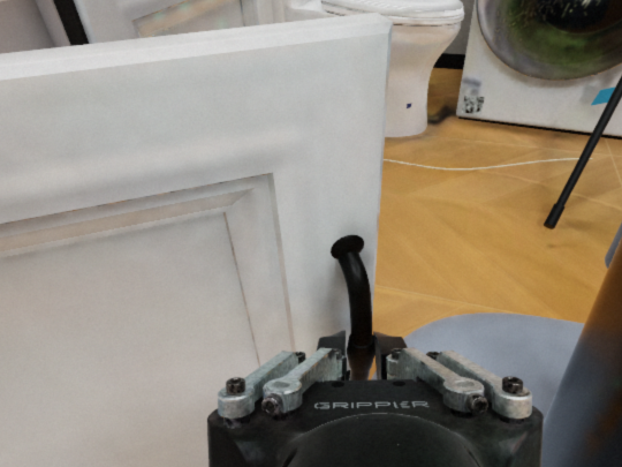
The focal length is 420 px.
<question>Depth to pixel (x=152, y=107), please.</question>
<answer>~5.4 in</answer>
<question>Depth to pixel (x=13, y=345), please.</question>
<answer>~7.5 in</answer>
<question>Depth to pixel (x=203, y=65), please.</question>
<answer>~5.3 in</answer>
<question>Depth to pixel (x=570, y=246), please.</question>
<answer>~39.7 in</answer>
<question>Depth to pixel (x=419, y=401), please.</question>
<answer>~4.8 in</answer>
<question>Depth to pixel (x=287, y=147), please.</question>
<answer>~6.2 in</answer>
